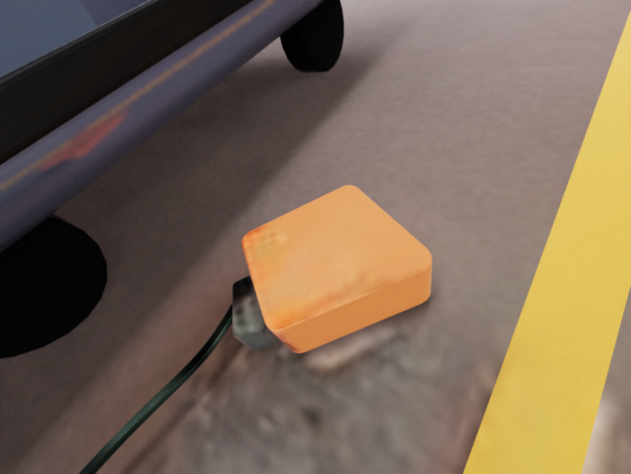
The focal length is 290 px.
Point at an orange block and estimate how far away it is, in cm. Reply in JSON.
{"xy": [285, 297], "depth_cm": 17.2}
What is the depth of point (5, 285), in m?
0.216
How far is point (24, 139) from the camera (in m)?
0.158
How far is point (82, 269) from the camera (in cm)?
25.5
